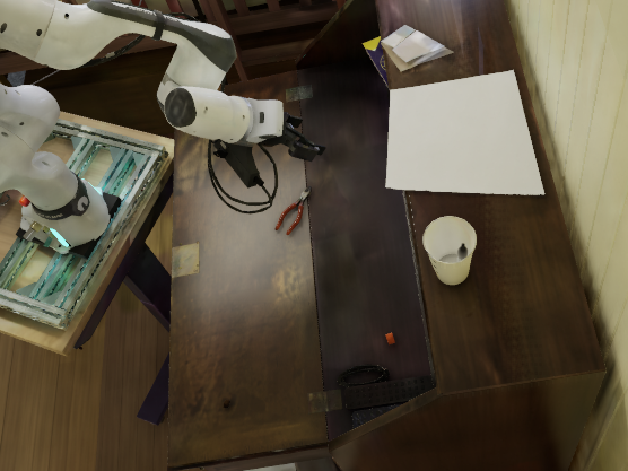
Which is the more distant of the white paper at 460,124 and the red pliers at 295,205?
The red pliers.
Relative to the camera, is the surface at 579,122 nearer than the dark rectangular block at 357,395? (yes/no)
Yes.
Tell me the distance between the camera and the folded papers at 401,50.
About 161 cm.
